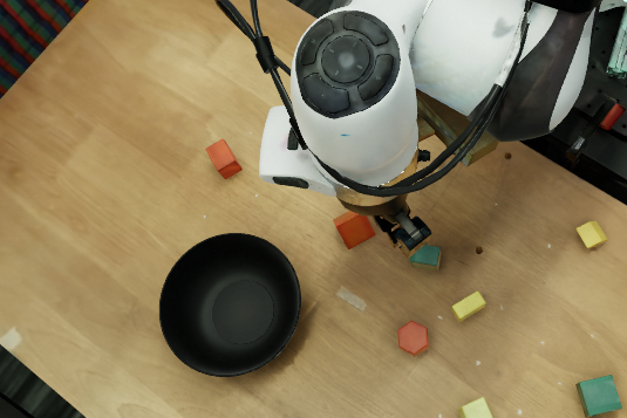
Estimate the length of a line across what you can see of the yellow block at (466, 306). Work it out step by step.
True size: about 3.9 cm
Edge pixels: (454, 314), (482, 297)
Size in the image = sqrt((482 - 454)^2 + (314 - 297)^2) = 33 px
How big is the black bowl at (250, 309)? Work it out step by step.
True size: about 17.1 cm
Edge pixels: (230, 233), (230, 377)
Size in the image = 377 - 233 = 144 px
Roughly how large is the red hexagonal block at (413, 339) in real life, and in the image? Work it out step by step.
True size: about 4.2 cm
Edge pixels: (411, 321), (415, 356)
Size in the image = sqrt((415 - 411)^2 + (356 - 321)^2) = 35 px
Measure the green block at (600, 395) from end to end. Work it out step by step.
True size: about 4.3 cm
Edge pixels: (580, 400), (617, 391)
Size in the image = sqrt((617 - 580)^2 + (400 - 391)^2) = 38 px
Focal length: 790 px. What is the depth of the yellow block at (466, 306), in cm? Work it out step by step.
Depth = focal length * true size / size in the image = 790 * 3.9 / 33 = 93.4 cm
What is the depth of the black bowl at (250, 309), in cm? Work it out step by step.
Depth = focal length * true size / size in the image = 790 * 17.1 / 144 = 93.8 cm
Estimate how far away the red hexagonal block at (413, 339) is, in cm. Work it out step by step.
Depth = focal length * true size / size in the image = 790 * 4.2 / 35 = 94.8 cm
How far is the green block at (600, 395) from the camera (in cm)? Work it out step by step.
Depth = focal length * true size / size in the image = 790 * 4.3 / 38 = 89.4 cm
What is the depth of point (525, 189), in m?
1.011
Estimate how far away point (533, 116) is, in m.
0.542
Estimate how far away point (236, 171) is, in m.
1.053
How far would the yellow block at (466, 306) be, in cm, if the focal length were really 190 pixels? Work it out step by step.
Depth = focal length * true size / size in the image = 190 * 3.9 / 33 = 22.5 cm
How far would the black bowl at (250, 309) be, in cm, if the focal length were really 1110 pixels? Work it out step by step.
Depth = focal length * true size / size in the image = 1110 * 17.1 / 144 = 131.8 cm
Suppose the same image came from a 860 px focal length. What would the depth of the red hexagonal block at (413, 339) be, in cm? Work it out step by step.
Depth = focal length * true size / size in the image = 860 * 4.2 / 35 = 103.2 cm
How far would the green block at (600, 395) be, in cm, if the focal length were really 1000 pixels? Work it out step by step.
Depth = focal length * true size / size in the image = 1000 * 4.3 / 38 = 113.2 cm
